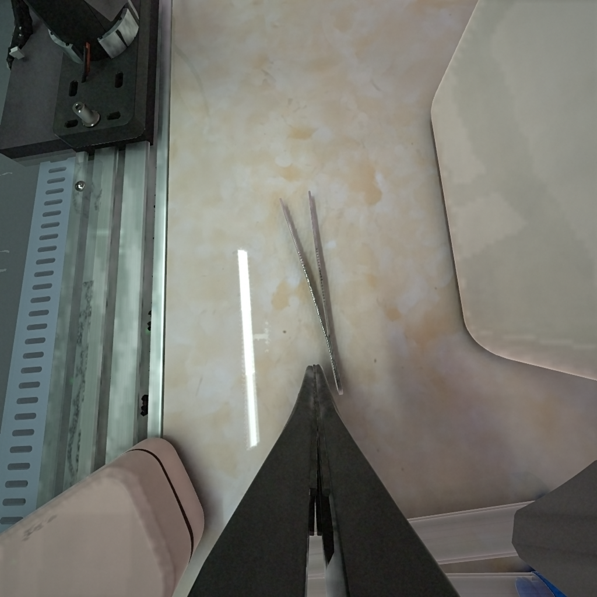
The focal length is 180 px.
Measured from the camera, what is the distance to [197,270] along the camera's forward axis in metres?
0.134

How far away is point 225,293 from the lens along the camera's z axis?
130 millimetres

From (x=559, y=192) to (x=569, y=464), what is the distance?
0.148 meters

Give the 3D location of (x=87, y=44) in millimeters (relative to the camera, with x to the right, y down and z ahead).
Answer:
(-162, -195, 136)

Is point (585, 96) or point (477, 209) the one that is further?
point (477, 209)

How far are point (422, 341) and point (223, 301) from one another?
13.8 cm

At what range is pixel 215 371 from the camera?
123 mm

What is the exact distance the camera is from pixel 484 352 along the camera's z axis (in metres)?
0.110

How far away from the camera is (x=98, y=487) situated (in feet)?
0.285

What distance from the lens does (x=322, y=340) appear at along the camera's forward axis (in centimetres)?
12.0

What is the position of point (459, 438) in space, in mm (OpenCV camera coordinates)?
(95, 83, 105)

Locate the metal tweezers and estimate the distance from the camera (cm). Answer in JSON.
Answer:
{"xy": [340, 390], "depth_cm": 10.4}

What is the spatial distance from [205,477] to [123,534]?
0.038m

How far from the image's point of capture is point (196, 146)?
151 mm

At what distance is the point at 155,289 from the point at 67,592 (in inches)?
5.96

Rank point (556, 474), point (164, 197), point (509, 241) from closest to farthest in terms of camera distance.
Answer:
point (509, 241) → point (556, 474) → point (164, 197)

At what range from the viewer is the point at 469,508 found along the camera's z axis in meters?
0.100

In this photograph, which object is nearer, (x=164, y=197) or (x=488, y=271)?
(x=488, y=271)
